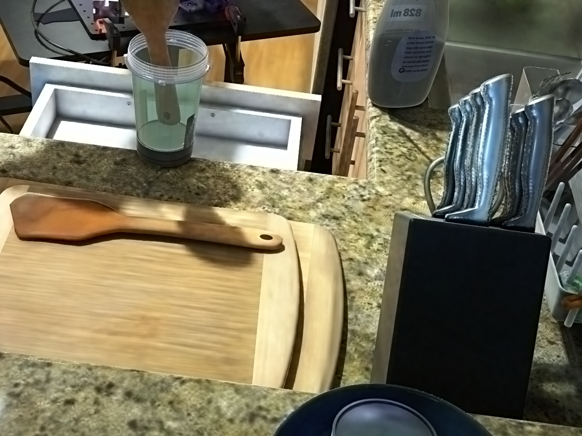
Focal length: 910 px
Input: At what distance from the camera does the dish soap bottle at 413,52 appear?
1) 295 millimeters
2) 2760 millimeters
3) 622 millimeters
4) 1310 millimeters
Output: 4) 1310 millimeters
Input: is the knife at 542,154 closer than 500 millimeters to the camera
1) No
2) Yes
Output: 1) No
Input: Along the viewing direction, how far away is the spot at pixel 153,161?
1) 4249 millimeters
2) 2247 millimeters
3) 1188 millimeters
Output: 3) 1188 millimeters
